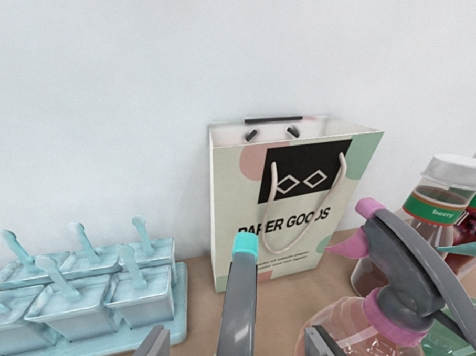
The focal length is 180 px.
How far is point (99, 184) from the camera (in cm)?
22.6
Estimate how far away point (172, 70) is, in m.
0.185
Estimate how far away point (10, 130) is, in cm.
18.0
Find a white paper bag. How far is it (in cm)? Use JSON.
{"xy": [279, 202], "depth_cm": 17.8}
